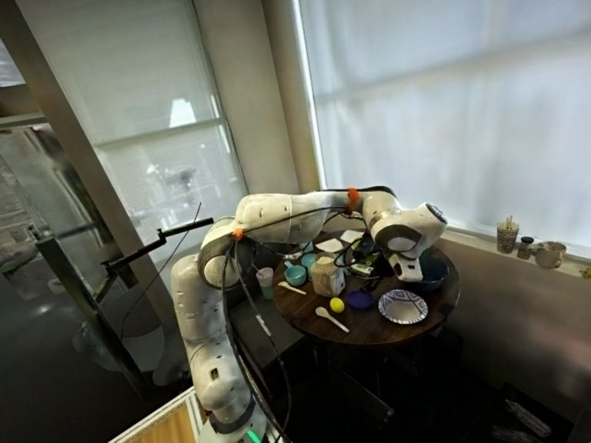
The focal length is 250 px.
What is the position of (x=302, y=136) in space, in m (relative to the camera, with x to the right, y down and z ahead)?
(0.059, -0.768, 2.241)

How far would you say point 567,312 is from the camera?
3.728 ft

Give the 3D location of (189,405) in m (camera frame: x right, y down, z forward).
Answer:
(-0.383, 0.667, 0.898)

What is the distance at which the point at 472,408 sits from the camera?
1.441m

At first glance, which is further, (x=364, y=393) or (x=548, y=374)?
(x=548, y=374)

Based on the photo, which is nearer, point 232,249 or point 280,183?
point 232,249

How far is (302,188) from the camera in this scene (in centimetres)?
257.9

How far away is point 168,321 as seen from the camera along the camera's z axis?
1.937 meters

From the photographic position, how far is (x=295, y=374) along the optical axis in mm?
1733

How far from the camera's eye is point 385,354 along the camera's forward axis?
1169mm

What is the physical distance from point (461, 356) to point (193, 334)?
1943 millimetres

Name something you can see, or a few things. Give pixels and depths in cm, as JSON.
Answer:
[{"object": "patterned paper bowl", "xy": [401, 300], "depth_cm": 87.4}, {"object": "purple jar lid", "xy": [361, 300], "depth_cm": 91.8}, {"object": "large teal measuring cup", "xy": [297, 271], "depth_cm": 111.5}, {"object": "mug", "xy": [550, 254], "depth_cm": 109.5}]

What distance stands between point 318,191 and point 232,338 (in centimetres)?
37.2

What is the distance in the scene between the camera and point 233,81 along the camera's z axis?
2017mm

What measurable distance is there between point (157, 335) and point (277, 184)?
1607 mm

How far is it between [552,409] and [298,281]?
1.634m

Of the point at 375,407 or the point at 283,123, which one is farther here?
the point at 283,123

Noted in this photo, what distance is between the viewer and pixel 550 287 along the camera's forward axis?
1151 millimetres
